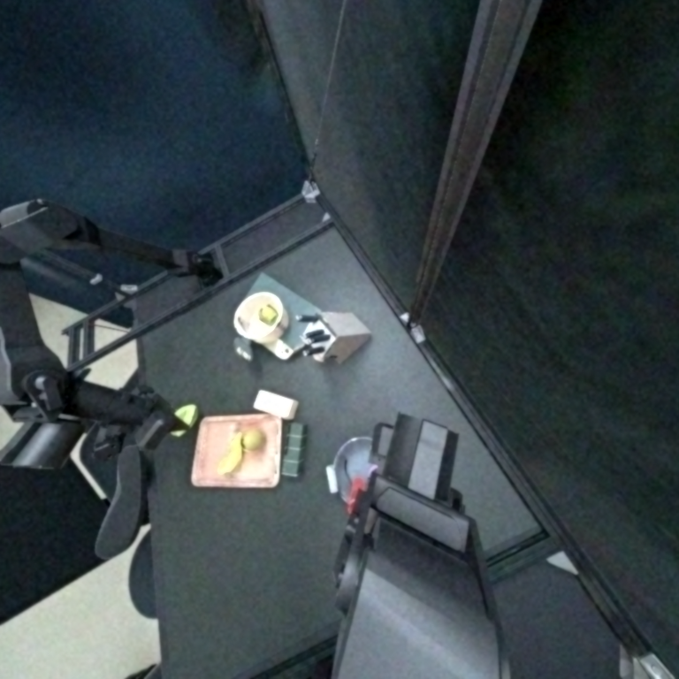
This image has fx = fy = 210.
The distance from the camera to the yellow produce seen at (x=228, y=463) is 0.46 m.
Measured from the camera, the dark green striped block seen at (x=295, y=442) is 0.45 m away.
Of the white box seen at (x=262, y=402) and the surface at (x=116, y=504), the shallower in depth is the white box seen at (x=262, y=402).
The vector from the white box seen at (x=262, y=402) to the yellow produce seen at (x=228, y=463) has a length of 0.14 m.
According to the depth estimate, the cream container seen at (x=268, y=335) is 0.50 m from the camera.
